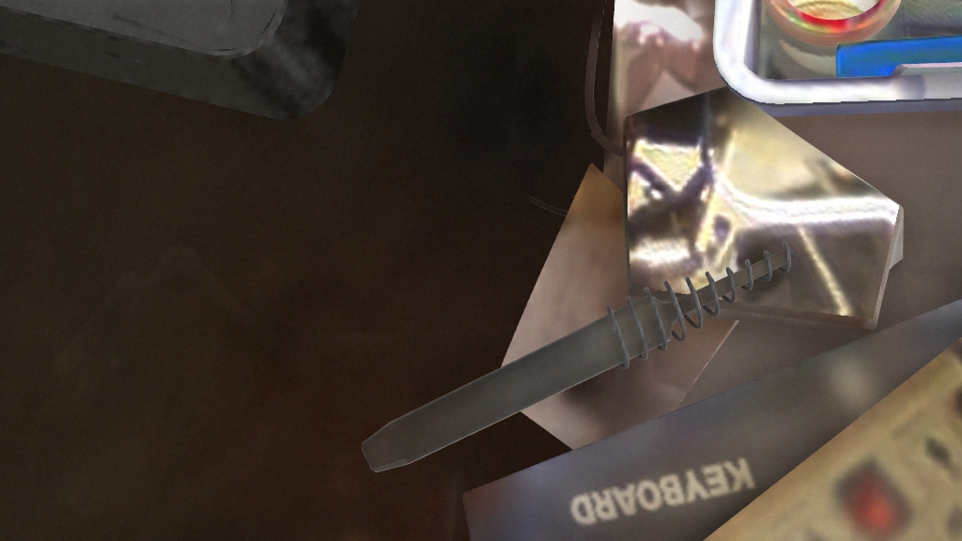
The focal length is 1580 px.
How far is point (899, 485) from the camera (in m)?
0.53
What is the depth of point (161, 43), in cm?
125.3
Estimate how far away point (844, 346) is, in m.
0.57
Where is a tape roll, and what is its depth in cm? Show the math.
Position in the image: (782, 14)
Opposite edges: (775, 23), (887, 23)
Span in pixels = 887 - 775 = 112 px
True span ≈ 4.2 cm
Distance from the camera = focal length · true span / span in pixels = 1580 · 4.2 / 112 = 59.2 cm
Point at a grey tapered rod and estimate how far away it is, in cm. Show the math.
Position in the image: (598, 346)
Opposite edges: (482, 376), (503, 419)
Span in pixels = √((503 - 482)² + (419 - 376)²) = 48 px
True span ≈ 1.7 cm
Distance from the camera = focal length · true span / span in pixels = 1580 · 1.7 / 48 = 56.0 cm
